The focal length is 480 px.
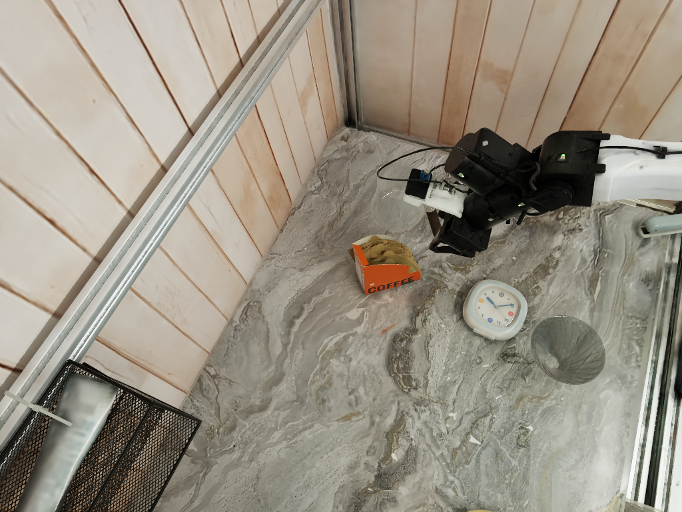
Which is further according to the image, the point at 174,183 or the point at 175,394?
the point at 175,394

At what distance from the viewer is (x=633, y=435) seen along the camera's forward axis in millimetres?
754

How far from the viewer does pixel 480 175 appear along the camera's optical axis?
1.944 feet

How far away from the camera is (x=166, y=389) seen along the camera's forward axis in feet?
2.548

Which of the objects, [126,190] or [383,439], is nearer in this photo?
[126,190]

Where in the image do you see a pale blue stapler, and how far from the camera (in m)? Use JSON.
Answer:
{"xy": [667, 222], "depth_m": 0.875}

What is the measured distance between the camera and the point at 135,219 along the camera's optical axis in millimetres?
556

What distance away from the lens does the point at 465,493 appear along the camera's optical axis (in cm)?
73.4

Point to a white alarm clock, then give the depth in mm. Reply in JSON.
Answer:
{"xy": [491, 315], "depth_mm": 823}

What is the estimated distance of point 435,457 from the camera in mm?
761

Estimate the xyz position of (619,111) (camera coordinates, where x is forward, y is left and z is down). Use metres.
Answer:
(0.872, -0.509, -0.264)

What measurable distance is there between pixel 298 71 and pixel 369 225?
32.3 cm

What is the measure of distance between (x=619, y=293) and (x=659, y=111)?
0.329 meters

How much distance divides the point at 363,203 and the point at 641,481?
67.4 cm

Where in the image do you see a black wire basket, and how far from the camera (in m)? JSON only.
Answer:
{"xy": [159, 406], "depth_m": 0.466}

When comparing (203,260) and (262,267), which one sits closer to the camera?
(203,260)

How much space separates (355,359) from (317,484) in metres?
0.209

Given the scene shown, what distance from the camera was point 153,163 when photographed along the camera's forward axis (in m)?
0.592

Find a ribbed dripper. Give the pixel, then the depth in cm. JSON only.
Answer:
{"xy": [562, 331], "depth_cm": 77.6}

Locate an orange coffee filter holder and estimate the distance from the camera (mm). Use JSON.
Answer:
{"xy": [379, 282], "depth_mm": 860}

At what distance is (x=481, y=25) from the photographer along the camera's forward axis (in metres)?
0.838

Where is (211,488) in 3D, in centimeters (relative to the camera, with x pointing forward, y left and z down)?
(76.7, 20.9, 37.4)
